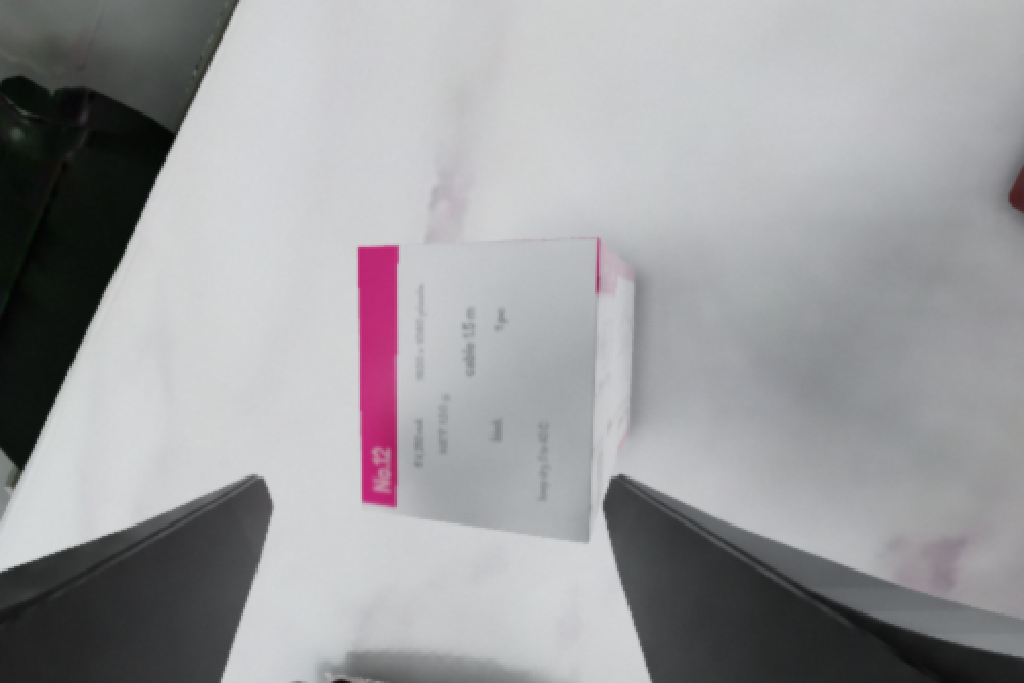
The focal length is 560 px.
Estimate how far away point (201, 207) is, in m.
0.329
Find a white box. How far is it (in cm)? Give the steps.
Position in the image: (471, 395)
Opposite edges: (495, 241), (495, 529)
Size in the image = 529 - 241 = 288 px
Physical size ~ 7.6 cm
Depth = focal length * physical size / size in the image = 560 * 7.6 / 288 = 14.8 cm
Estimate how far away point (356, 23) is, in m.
0.282
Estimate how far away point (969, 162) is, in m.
0.204
